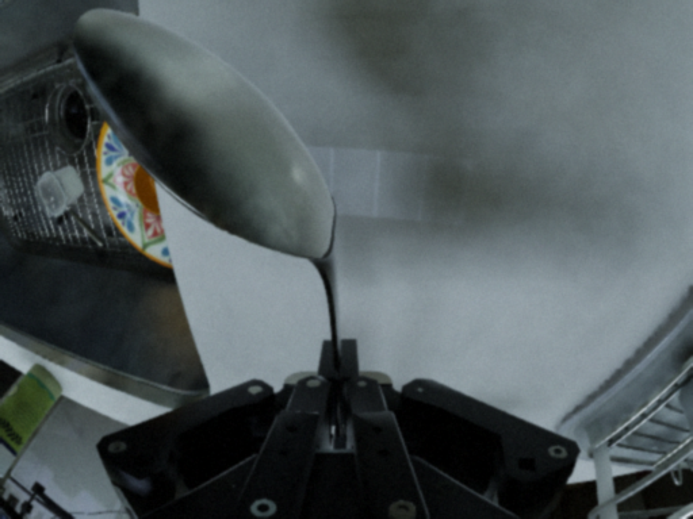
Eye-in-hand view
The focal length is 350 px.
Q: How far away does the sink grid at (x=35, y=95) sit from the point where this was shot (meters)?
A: Maybe 0.377 meters.
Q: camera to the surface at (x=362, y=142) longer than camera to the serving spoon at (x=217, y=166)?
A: yes
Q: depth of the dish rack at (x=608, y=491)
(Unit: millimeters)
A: Roughly 169 millimeters from the viewpoint.
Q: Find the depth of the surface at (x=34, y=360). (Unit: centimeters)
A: It's roughly 35.3 centimeters from the lens.
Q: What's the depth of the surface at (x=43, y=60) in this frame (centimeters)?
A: The camera is 35.1 centimeters from the surface at (x=43, y=60).
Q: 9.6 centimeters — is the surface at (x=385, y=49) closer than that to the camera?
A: no
